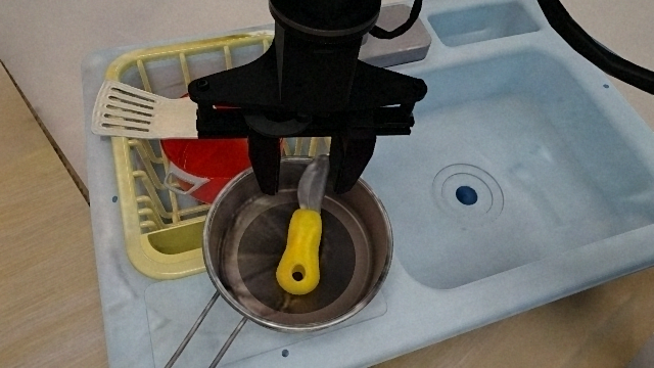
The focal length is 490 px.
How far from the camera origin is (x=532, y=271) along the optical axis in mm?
294

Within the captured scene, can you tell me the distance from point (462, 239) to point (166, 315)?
22.1 centimetres

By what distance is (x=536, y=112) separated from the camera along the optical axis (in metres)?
0.442

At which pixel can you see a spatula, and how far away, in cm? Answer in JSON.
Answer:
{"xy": [178, 111], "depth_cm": 33.1}

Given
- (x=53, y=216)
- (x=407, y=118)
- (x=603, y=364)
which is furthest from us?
(x=53, y=216)

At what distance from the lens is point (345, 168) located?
236mm

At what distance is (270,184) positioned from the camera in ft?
0.796

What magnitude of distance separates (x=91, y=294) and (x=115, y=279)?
3.92 inches

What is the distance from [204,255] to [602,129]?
315 millimetres

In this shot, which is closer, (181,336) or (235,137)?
(235,137)

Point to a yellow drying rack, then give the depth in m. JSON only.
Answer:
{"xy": [170, 250], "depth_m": 0.307}

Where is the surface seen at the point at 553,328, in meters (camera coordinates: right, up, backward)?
(0.169, -0.108, -0.367)

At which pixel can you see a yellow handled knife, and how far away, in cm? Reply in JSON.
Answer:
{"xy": [298, 261], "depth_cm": 25.6}

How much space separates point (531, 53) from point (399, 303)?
0.843 ft

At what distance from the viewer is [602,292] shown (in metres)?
0.385

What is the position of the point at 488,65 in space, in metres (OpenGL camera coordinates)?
(0.134, 0.098, -0.407)

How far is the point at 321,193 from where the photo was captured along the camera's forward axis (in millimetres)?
274

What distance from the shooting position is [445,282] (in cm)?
35.2

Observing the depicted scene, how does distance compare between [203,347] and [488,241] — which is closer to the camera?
[203,347]

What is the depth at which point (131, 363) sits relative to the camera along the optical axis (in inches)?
9.79
